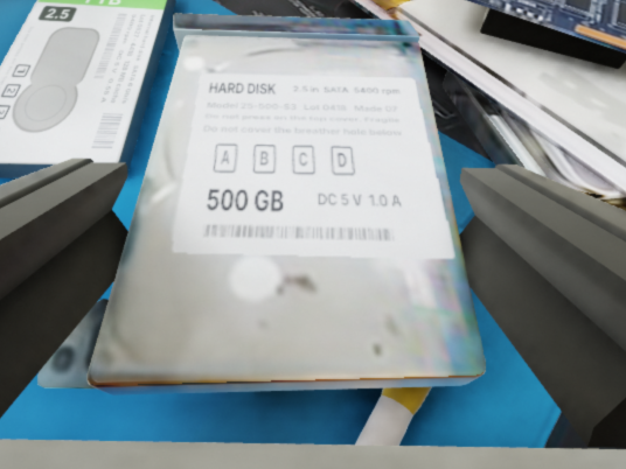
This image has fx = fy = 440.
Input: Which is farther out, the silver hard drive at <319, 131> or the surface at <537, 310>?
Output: the silver hard drive at <319, 131>
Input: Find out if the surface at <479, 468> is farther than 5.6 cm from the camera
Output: no
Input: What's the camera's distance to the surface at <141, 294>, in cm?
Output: about 9 cm
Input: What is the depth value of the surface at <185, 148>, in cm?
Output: about 11 cm
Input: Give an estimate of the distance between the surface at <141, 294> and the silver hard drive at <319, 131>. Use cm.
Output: about 6 cm
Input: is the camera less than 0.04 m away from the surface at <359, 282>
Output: no
